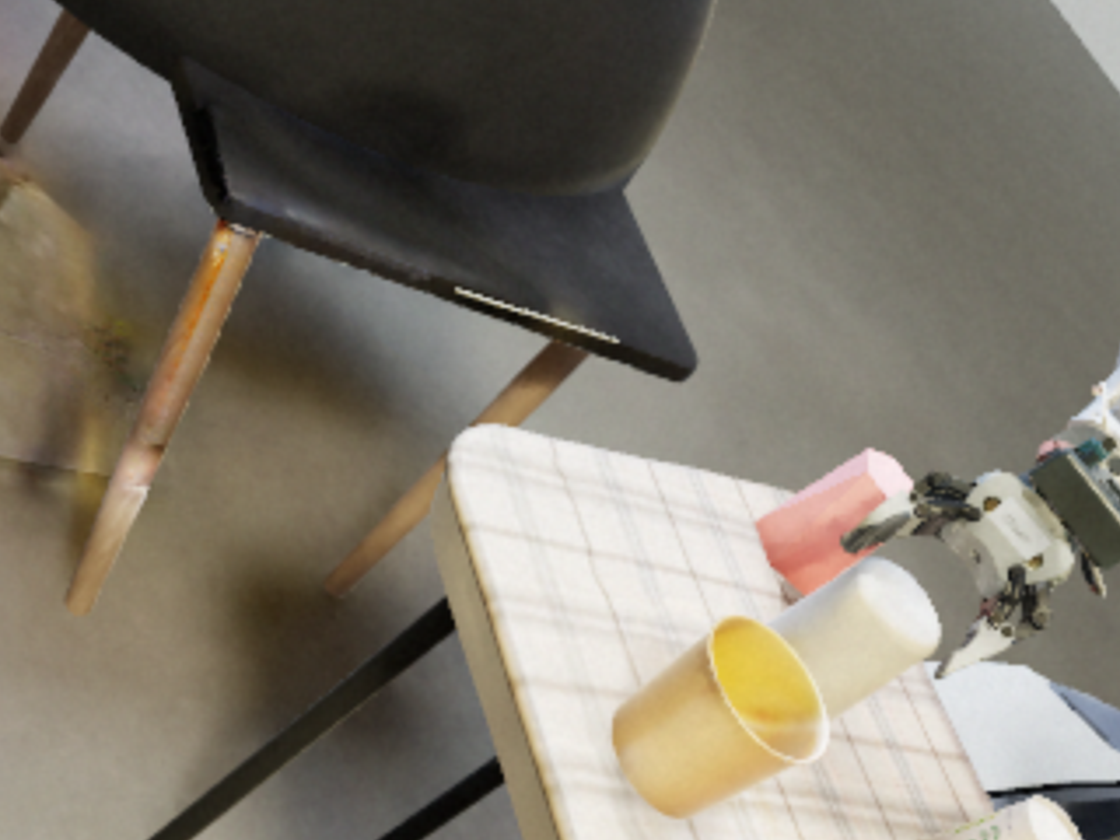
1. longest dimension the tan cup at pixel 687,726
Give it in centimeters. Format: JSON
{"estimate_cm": 11.8}
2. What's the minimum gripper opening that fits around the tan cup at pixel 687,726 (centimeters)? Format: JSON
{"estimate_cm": 7.5}
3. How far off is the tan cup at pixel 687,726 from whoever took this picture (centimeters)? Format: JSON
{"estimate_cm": 85.3}
